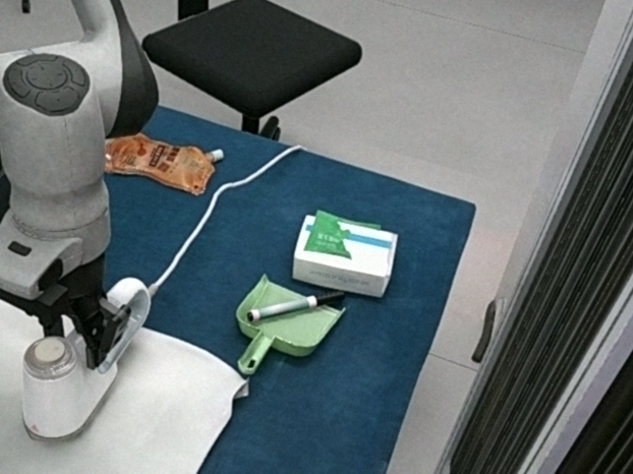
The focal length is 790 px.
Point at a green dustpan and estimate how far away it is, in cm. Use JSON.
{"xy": [278, 330], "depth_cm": 104.1}
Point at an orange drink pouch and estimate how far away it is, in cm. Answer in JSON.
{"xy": [122, 159], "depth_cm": 127.1}
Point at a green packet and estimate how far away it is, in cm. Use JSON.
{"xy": [328, 243], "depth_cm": 111.4}
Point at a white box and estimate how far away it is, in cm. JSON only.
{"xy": [370, 280], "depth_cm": 108.6}
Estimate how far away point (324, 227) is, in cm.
113.9
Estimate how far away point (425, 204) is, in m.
1.268
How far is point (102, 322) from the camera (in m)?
0.831
